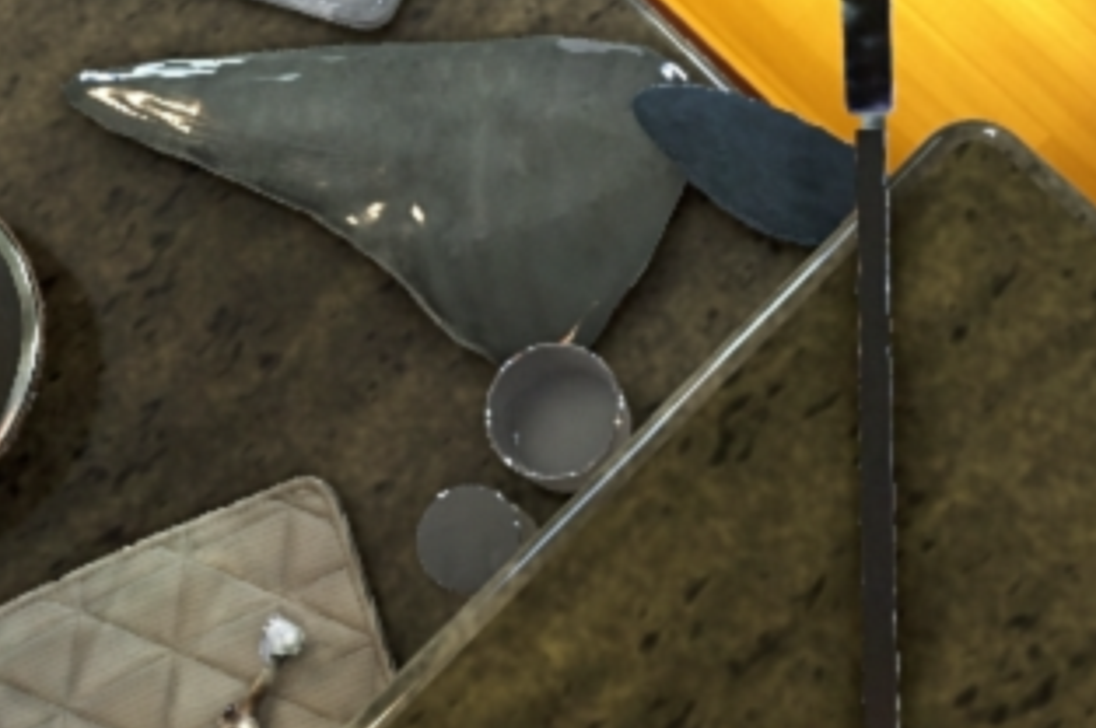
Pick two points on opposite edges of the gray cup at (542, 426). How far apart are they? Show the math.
Actual size: about 7.3 cm
Edge pixels: (507, 462), (605, 364)
Size in the image = sqrt((605 - 507)^2 + (462 - 364)^2) = 139 px
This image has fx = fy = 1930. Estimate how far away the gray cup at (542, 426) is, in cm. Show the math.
Distance = focal length * actual size / size in the image = 1930 * 7.3 / 139 = 101.4 cm
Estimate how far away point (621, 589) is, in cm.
84.0
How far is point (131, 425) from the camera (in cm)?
104.7
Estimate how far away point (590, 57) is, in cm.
109.1
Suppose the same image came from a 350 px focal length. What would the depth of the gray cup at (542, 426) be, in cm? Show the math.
Distance = focal length * actual size / size in the image = 350 * 7.3 / 139 = 18.4 cm
